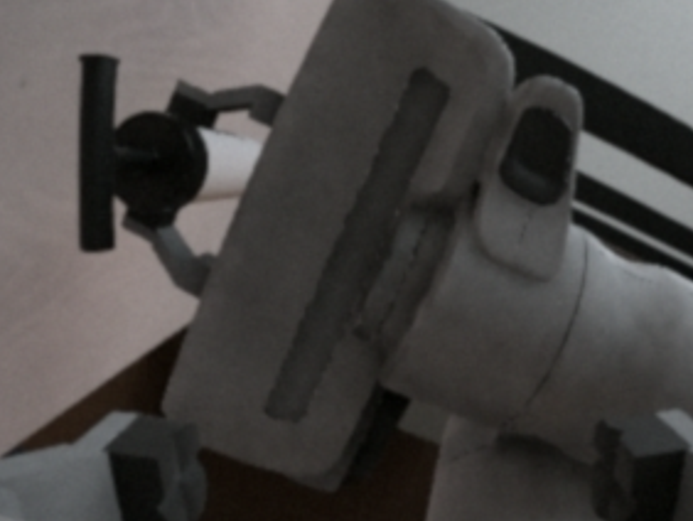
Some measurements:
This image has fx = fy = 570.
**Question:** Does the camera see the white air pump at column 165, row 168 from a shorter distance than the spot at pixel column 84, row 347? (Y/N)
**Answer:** Y

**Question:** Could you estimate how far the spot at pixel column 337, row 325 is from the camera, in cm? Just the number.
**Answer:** 20.9

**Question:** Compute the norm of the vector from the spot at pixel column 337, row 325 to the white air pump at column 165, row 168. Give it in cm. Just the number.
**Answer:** 8.5

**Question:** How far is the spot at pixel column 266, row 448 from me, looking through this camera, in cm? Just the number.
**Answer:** 21.7

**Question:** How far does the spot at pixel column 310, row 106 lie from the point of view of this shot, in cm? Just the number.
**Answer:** 19.5

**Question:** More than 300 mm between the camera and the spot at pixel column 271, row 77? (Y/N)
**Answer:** Y

